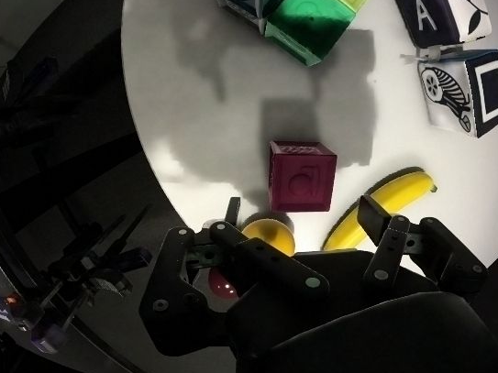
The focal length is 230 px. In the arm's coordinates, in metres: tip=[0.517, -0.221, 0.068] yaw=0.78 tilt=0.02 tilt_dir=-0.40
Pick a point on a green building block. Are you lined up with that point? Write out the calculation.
Green building block: pixel (315, 11)
Spot straight below the gripper: (294, 187)
Offset right in the picture ≈ 0.013 m
Offset up in the picture ≈ 0.148 m
Picture right, in the arm's axes = (cos(yaw), sin(yaw)) = (cos(0.78), sin(0.78)) = (0.711, 0.703)
Picture up, in the arm's axes = (-sin(yaw), cos(yaw)) = (-0.703, 0.711)
Move = offset right × picture right + offset up × picture up = 0.013 × (0.711, 0.703) + 0.148 × (-0.703, 0.711) = (-0.095, 0.114) m
Goal = tip + move = (0.517, -0.221) + (-0.095, 0.114) = (0.422, -0.107) m
Distance to move = √((-0.095)² + 0.114²) = 0.148 m
Lined up (within 0.02 m)? 0.148 ≥ 0.02, so no
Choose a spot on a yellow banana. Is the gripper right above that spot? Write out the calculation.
Yellow banana: pixel (409, 192)
Spot straight below the gripper: (294, 187)
Offset right in the picture ≈ 0.137 m
Offset up in the picture ≈ -0.018 m
Picture right, in the arm's axes = (cos(yaw), sin(yaw)) = (cos(0.78), sin(0.78)) = (0.711, 0.703)
Picture up, in the arm's axes = (-sin(yaw), cos(yaw)) = (-0.703, 0.711)
Move = offset right × picture right + offset up × picture up = 0.137 × (0.711, 0.703) + (-0.018) × (-0.703, 0.711) = (0.110, 0.084) m
Goal = tip + move = (0.517, -0.221) + (0.110, 0.084) = (0.627, -0.137) m
Distance to move = √(0.110² + 0.084²) = 0.138 m
Lined up (within 0.02 m)? 0.138 ≥ 0.02, so no
